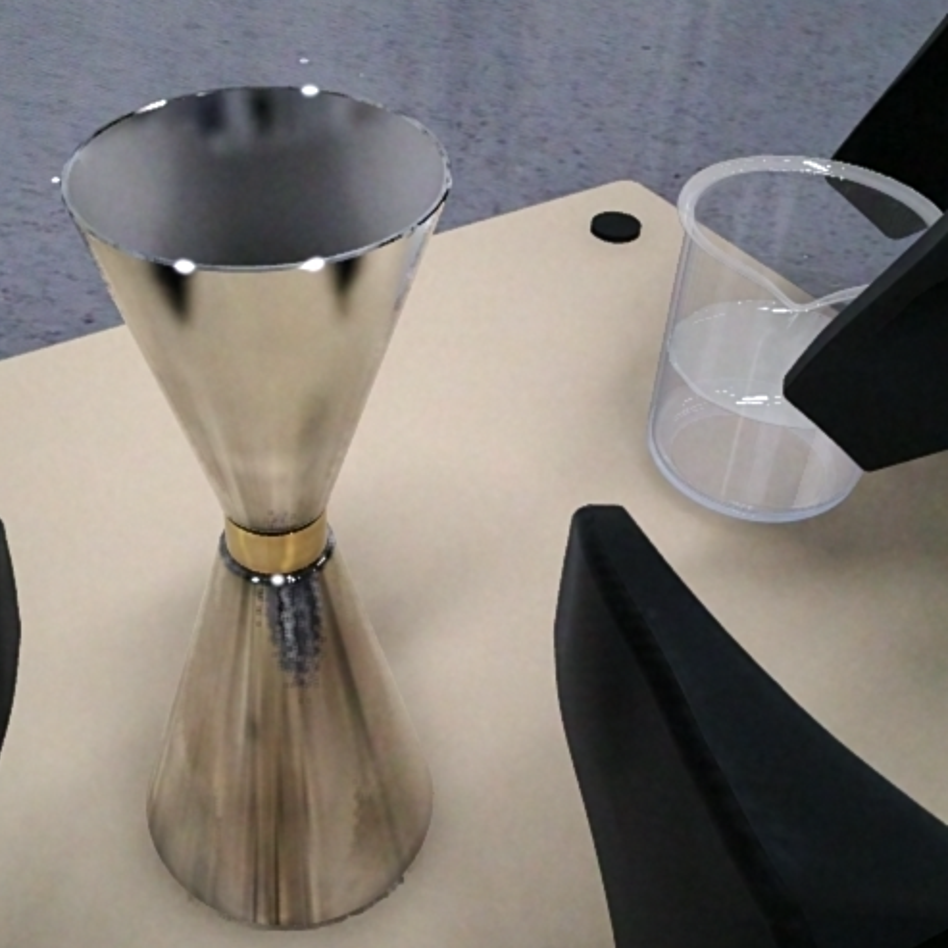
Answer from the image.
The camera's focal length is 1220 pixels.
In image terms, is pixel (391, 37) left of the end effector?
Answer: No.
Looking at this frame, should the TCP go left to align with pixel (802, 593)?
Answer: No.
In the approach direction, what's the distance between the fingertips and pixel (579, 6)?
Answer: 0.424 m.
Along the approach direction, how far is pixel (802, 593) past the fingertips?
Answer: 0.070 m.
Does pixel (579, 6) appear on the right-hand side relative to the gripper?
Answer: Yes.
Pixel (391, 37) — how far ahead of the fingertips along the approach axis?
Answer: 0.391 m.
